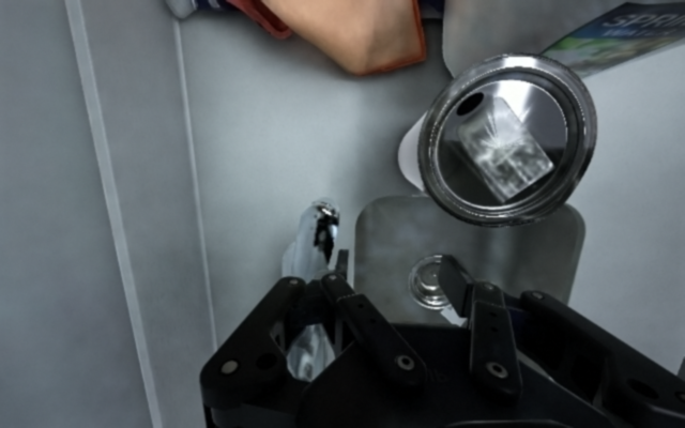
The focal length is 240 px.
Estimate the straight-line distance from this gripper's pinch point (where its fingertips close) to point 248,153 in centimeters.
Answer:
21.8

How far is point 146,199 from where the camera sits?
9.23 inches

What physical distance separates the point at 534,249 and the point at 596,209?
0.110 m

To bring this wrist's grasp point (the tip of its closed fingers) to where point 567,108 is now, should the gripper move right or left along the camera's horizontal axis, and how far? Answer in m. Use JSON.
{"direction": "right", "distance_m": 0.084}

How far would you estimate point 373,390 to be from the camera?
0.215 ft

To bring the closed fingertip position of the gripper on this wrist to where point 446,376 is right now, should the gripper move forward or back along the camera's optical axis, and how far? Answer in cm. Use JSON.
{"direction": "back", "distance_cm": 9.8}

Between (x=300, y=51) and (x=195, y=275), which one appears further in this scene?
(x=195, y=275)

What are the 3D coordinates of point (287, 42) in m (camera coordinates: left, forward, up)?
(0.059, 0.258, 0.185)

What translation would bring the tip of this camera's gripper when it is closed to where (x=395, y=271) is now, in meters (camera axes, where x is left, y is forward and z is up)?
(-0.069, 0.301, -0.078)

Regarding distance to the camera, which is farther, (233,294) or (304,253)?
(233,294)

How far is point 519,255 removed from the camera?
396mm

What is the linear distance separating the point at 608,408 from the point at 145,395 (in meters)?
0.363

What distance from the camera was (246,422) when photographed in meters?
0.066

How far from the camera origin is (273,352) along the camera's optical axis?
7.4 cm

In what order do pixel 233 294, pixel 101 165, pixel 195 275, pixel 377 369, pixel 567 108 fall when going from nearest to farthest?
pixel 377 369
pixel 567 108
pixel 101 165
pixel 195 275
pixel 233 294

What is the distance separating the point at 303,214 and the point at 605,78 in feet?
1.093

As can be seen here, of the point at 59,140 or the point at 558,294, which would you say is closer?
the point at 59,140

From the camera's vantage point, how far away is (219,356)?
0.071m

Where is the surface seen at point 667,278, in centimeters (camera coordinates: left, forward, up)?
(-38.0, 28.1, -7.6)

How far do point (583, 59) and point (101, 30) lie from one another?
0.350m

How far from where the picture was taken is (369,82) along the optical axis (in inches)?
10.26

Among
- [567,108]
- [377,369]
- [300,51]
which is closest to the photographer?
[377,369]

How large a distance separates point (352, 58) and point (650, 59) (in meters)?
0.292

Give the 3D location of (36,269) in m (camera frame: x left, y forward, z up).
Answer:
(0.208, 0.164, -0.038)

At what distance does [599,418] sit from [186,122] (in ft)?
1.216

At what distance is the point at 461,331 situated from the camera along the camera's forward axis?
8.9cm

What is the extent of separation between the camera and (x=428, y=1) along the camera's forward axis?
0.749 ft
